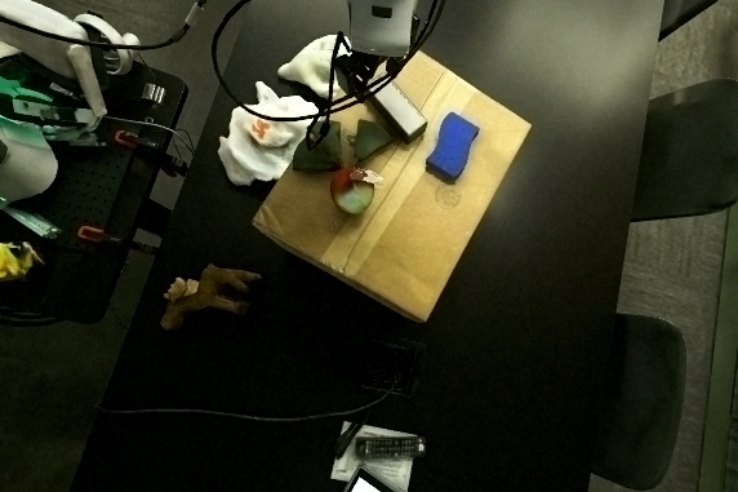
Measured from the camera, the blue wavy block near x=454, y=131 is 0.618 meters away.
The physical width of the blue wavy block near x=454, y=131 comes out to 0.065 meters.
Lengthwise, the blue wavy block near x=454, y=131 comes in at around 0.115 meters.
The grey block near x=407, y=129 is at a depth of 0.596 meters.
